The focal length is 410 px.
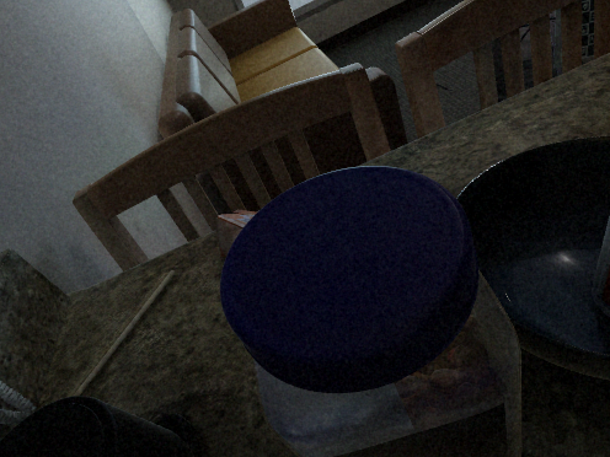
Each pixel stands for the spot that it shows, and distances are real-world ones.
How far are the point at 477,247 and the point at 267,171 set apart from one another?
111.1 cm

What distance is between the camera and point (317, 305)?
160 mm

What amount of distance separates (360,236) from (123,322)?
38.0 centimetres

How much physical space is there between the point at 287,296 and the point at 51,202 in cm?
58.6

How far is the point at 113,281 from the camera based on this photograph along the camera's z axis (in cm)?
52.2

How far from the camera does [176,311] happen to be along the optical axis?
0.44 meters

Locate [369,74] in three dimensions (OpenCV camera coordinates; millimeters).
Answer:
(204, -495, 1319)

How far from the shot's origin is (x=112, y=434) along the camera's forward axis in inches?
9.01

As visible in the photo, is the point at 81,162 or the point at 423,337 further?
the point at 81,162

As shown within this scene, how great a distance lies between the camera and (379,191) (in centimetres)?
19.6

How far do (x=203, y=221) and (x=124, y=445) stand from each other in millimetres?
1190

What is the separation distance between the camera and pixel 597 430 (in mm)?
249

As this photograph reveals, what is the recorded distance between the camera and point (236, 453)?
0.31 meters

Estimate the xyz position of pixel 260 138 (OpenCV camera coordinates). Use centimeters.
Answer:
(-6.9, -13.7, 61.2)

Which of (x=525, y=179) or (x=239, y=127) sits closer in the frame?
(x=525, y=179)

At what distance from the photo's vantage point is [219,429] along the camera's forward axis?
32.6 centimetres

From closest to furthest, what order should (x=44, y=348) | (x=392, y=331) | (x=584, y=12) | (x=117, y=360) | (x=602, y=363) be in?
1. (x=392, y=331)
2. (x=602, y=363)
3. (x=117, y=360)
4. (x=44, y=348)
5. (x=584, y=12)
